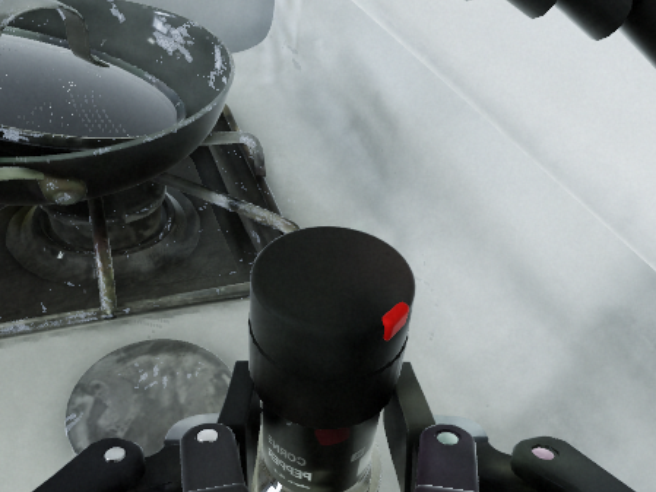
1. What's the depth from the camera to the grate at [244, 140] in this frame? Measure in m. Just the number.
0.373
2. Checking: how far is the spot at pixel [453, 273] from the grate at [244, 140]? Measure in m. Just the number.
0.156
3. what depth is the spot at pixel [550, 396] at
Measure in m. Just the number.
0.255
